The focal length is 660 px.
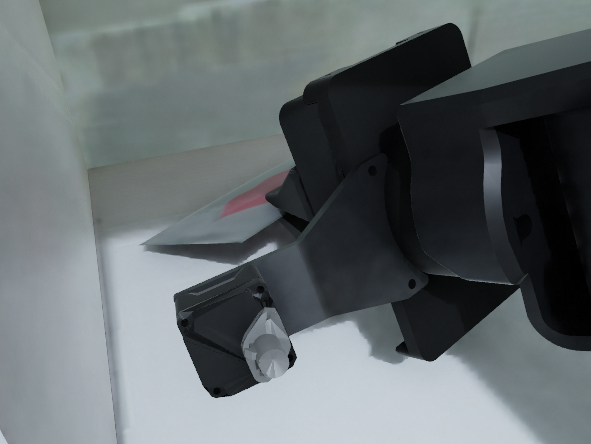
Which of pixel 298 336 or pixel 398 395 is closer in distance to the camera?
pixel 398 395

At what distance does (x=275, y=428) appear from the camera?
0.825 feet

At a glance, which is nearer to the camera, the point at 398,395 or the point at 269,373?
the point at 269,373

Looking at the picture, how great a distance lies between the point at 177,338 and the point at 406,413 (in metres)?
0.10

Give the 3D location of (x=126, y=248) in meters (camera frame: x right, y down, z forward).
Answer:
(-0.087, 0.014, 0.338)

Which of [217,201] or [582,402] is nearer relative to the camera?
[582,402]

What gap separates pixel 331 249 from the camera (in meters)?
0.20

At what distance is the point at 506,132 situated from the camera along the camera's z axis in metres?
0.17

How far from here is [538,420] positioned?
9.87 inches

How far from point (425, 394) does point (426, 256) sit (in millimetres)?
82

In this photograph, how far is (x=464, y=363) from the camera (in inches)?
10.76

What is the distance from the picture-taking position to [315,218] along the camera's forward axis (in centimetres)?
19.4

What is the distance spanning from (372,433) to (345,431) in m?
0.01

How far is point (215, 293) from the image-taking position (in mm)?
174

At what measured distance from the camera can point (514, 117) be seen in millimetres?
158

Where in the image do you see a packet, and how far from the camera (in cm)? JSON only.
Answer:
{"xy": [232, 220], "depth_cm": 29.2}

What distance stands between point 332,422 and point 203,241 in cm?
9.3

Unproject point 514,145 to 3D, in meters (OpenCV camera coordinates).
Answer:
(0.056, -0.020, 0.169)
